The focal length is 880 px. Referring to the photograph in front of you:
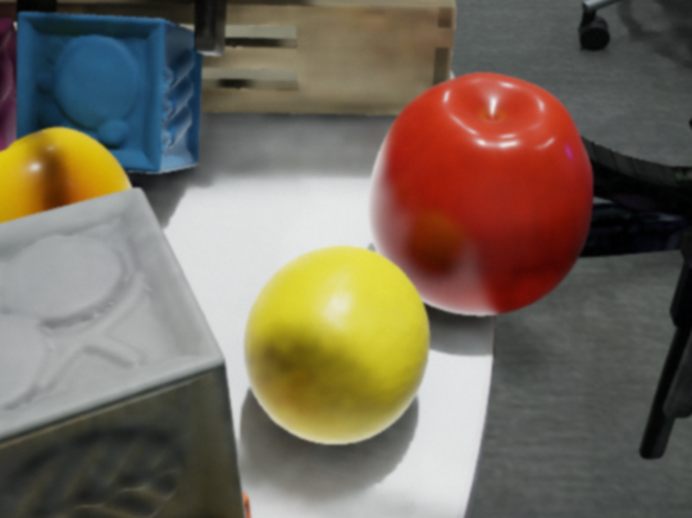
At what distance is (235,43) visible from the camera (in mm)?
376

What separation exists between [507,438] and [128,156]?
93.3 cm

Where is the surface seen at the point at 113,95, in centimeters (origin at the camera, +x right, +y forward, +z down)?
(-8.3, 31.4, -5.9)

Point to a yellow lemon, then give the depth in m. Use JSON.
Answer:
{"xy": [331, 382], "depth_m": 0.231}

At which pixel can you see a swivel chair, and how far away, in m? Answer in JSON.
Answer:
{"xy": [589, 29], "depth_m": 1.867}

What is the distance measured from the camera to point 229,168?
1.204 ft

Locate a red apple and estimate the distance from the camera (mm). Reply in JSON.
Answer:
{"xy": [523, 163], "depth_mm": 260}

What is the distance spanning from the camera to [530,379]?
1.234 metres

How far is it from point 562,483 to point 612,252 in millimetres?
742

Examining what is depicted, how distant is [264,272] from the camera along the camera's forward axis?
1.053ft

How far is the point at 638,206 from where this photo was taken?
0.419 meters

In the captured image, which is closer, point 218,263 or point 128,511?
point 128,511

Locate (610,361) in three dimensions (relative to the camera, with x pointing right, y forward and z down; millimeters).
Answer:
(375, 1257, 145)

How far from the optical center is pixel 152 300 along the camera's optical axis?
0.163 metres

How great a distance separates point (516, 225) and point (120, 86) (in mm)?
150

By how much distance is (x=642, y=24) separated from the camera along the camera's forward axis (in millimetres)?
1987

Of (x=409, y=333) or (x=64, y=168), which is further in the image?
(x=64, y=168)

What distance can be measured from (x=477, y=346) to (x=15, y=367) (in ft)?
0.584

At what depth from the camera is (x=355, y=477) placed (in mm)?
258

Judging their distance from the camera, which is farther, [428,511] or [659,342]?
[659,342]
